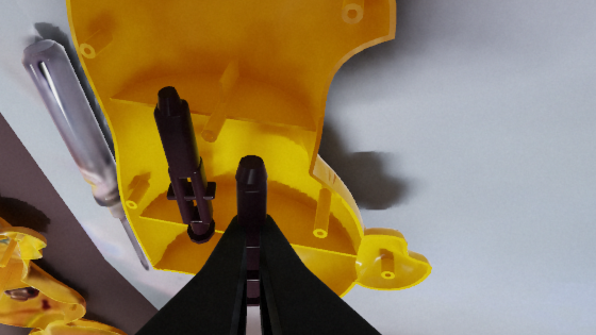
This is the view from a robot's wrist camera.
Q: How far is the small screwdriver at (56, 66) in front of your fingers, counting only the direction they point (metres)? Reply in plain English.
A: 0.04m more.
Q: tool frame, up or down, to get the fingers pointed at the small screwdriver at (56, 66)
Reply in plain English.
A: Shift up.
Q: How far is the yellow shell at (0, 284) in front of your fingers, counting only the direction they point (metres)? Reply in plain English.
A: 0.11m more.
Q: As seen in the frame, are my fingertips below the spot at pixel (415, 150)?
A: Yes.
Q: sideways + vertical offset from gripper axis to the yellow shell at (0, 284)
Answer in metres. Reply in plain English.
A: Shift 0.17m left and 0.14m down.
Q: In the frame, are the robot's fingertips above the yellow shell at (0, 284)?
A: Yes.
